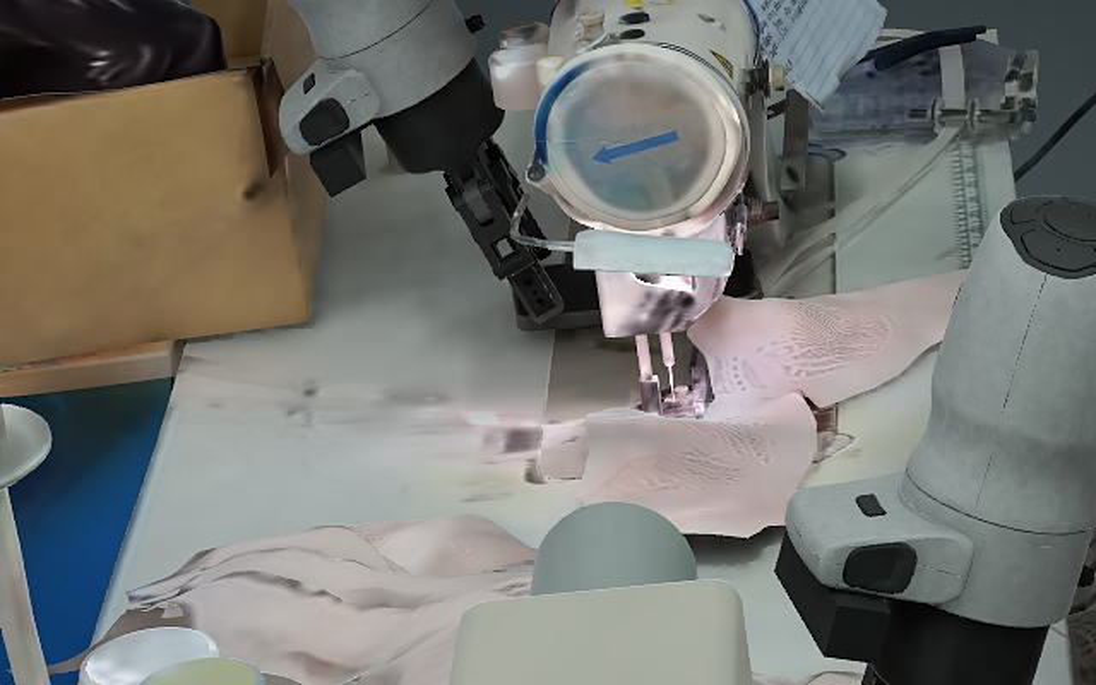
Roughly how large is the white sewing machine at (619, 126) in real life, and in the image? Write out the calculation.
True size ≈ 11.6 cm
Opposite edges: (544, 89), (727, 181)
Size in pixels = √((727 − 544)² + (181 − 89)²) = 205 px
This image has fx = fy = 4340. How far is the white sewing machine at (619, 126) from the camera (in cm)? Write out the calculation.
Distance from the camera = focal length × true size ÷ size in pixels = 4340 × 11.6 ÷ 205 = 245.6 cm
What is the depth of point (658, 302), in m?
2.530
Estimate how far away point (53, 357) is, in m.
2.780
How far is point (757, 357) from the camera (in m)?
2.599
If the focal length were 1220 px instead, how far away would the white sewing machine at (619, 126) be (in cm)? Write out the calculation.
Distance from the camera = focal length × true size ÷ size in pixels = 1220 × 11.6 ÷ 205 = 69.0 cm
